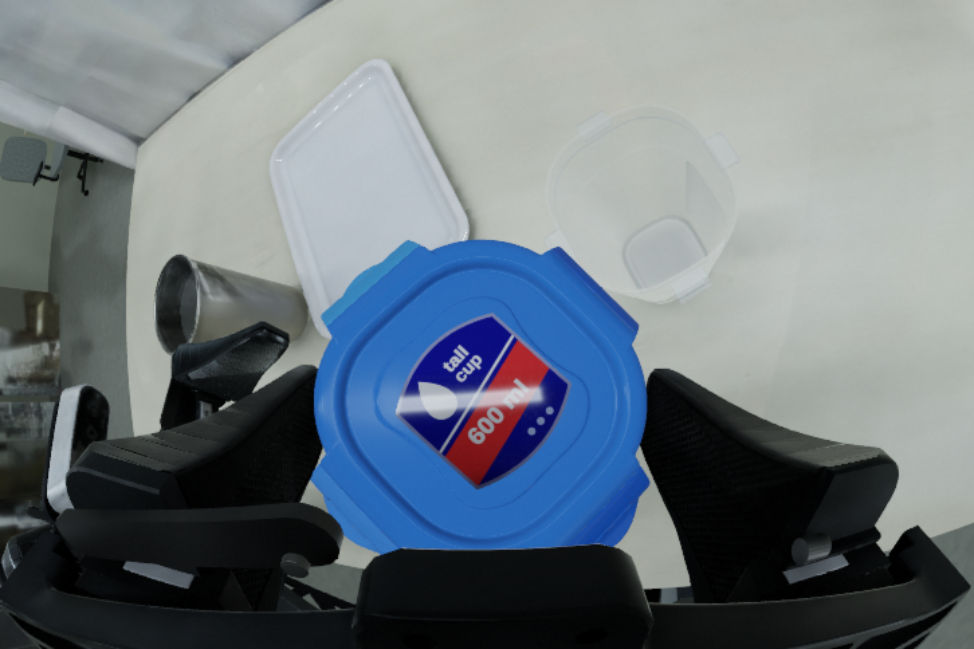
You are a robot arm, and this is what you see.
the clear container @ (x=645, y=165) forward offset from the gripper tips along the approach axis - 14.0 centimetres
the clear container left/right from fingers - right: 9.1 centimetres
